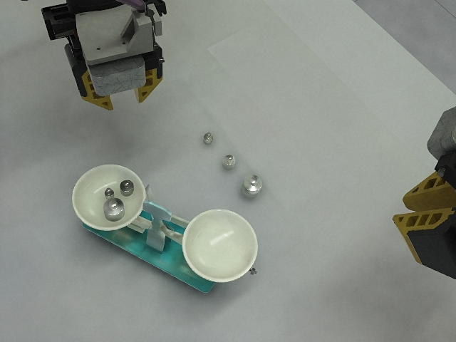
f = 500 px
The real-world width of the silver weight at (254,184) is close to 0.023 m.
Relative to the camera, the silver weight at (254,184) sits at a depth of 0.586 m.
